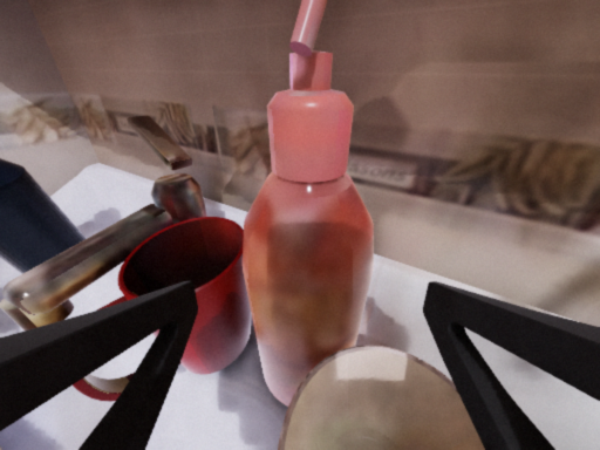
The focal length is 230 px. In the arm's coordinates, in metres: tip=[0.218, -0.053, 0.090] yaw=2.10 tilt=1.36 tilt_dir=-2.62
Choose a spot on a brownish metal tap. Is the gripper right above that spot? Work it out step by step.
Brownish metal tap: at (52, 304)
Spot straight below the gripper: (302, 423)
Gap right in the image ≈ -0.141 m
Gap up in the image ≈ 0.023 m
Image right, in the arm's axes = (cos(yaw), sin(yaw)) = (cos(2.10), sin(2.10)) = (-0.505, 0.863)
Image up, in the arm's axes = (-sin(yaw), cos(yaw)) = (-0.863, -0.505)
Move = gap right * image right + gap up * image up = -0.141 * (-0.505, 0.863) + 0.023 * (-0.863, -0.505) = (0.051, -0.133) m
New position = tip + move = (0.218, -0.053) + (0.051, -0.133) = (0.269, -0.186) m
Length of the move = sqrt(0.051^2 + (-0.133)^2) = 0.142 m
Lined up (within 0.02 m)? 0.142 >= 0.02, so no
